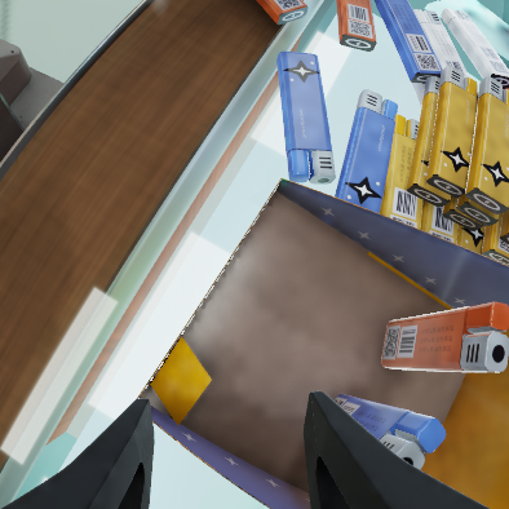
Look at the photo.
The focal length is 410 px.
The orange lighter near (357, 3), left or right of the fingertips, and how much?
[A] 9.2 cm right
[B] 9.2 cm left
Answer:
[A] 9.2 cm right
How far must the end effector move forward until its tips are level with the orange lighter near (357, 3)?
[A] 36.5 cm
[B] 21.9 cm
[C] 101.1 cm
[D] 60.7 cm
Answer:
[B] 21.9 cm
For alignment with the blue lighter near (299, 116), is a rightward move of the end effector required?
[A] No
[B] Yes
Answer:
[B] Yes
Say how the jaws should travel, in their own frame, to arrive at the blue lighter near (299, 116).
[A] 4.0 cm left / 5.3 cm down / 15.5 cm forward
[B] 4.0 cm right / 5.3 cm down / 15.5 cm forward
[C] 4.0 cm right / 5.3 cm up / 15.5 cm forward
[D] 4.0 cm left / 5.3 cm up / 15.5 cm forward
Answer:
[C] 4.0 cm right / 5.3 cm up / 15.5 cm forward
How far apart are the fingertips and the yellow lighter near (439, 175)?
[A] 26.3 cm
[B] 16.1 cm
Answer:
[B] 16.1 cm
